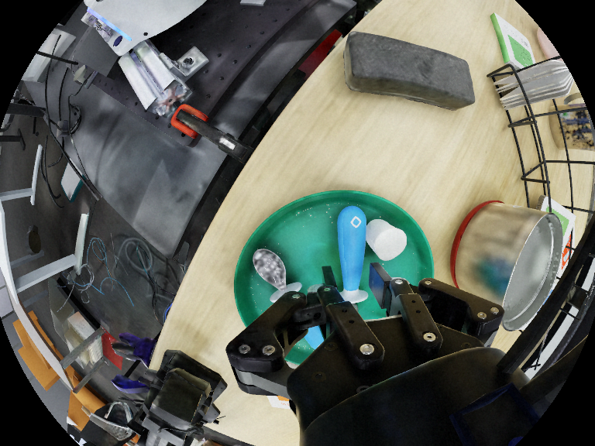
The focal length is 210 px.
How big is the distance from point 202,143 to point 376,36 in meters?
0.209

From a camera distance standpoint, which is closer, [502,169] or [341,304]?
[341,304]

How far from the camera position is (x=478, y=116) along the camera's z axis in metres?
0.155

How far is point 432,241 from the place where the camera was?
0.184 metres

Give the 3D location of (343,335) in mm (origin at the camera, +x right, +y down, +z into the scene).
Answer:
(18, 44, 75)

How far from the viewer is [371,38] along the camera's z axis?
0.122 metres

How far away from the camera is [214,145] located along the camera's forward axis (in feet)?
0.718

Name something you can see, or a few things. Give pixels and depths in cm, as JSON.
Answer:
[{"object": "dark grey block", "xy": [378, 76], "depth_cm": 13.0}, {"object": "black wire rack", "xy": [517, 124], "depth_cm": 13.0}, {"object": "blue handled spoon", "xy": [264, 265], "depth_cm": 18.5}, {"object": "silver round container", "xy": [494, 233], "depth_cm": 12.7}]

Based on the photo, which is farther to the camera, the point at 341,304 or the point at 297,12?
the point at 297,12

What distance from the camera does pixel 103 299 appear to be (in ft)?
3.724

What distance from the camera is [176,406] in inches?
4.58

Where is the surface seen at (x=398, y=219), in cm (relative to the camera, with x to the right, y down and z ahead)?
(8.9, -0.3, 17.5)

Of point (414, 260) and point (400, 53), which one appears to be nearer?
point (400, 53)

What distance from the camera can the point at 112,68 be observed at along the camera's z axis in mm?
142

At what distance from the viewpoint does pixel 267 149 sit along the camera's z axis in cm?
17.4

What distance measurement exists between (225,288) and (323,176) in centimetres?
14.3

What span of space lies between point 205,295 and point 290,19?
13.02 inches

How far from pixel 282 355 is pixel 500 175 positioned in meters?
0.279
